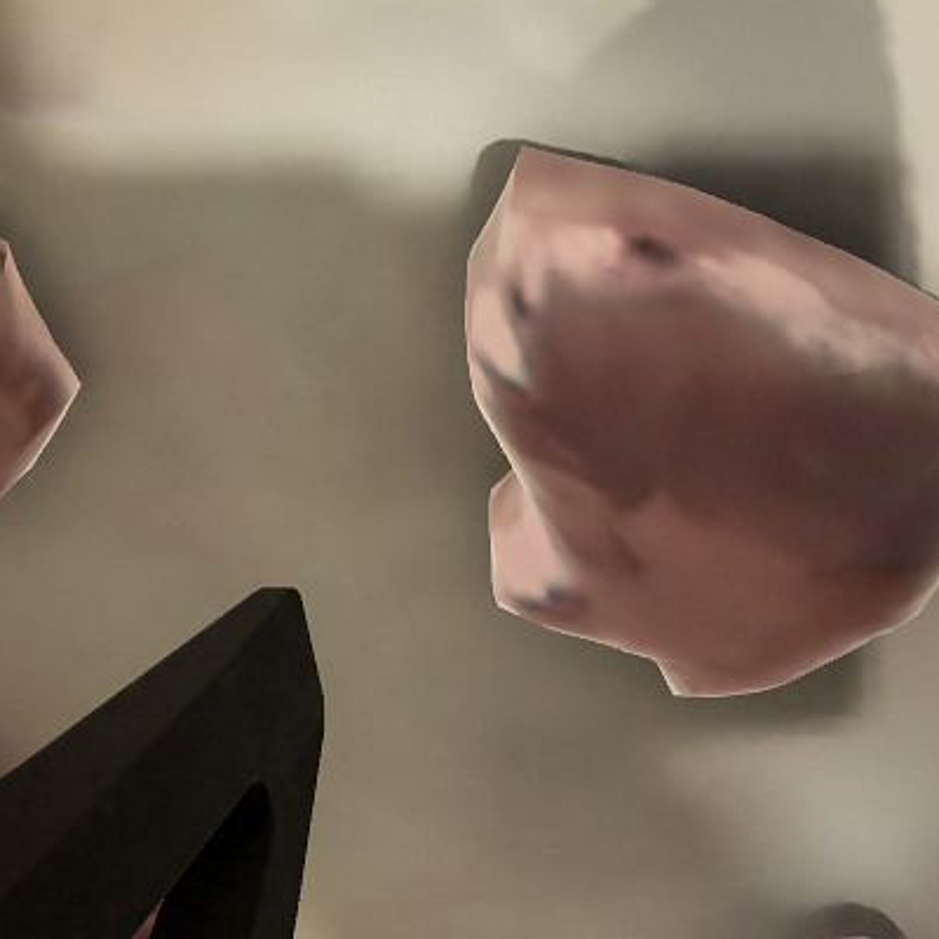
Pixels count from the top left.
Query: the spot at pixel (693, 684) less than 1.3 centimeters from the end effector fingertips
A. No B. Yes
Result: A
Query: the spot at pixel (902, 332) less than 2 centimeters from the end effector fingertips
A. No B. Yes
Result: A
